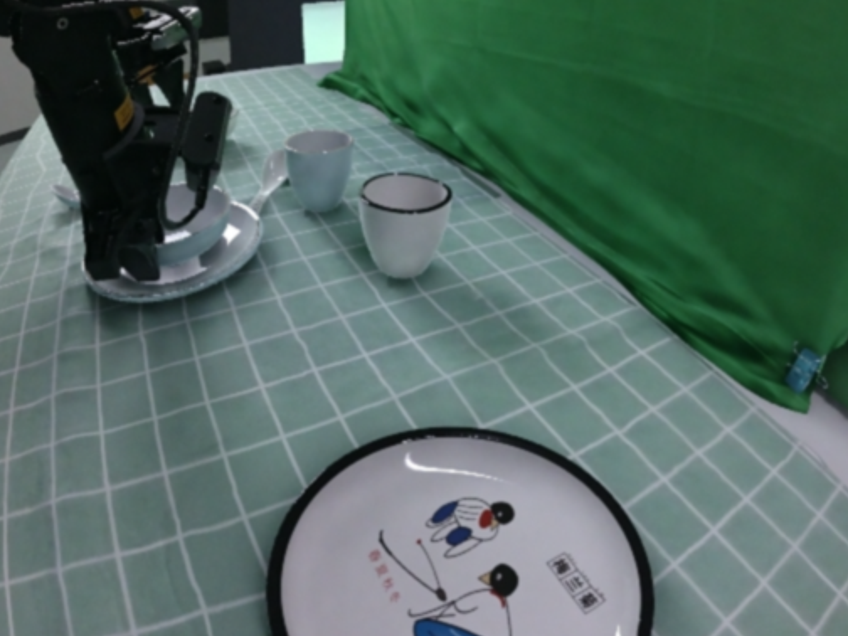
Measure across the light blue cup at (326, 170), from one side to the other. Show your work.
Real size ~ 6.7 cm
Edge pixels: (286, 170), (351, 170)
Size in the image = 351 - 286 = 65 px
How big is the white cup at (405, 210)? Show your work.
Real size ~ 9.2 cm
Edge pixels: (405, 173), (405, 277)
Size in the image = 277 - 173 = 104 px
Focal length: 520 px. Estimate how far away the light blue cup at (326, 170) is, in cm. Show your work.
Distance from the camera = focal length * real size / size in the image = 520 * 6.7 / 65 = 53.6 cm
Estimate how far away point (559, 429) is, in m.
0.326
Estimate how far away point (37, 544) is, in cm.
21.4
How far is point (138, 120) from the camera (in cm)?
28.6
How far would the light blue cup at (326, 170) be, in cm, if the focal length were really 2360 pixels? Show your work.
Distance from the camera = focal length * real size / size in the image = 2360 * 6.7 / 65 = 243.3 cm
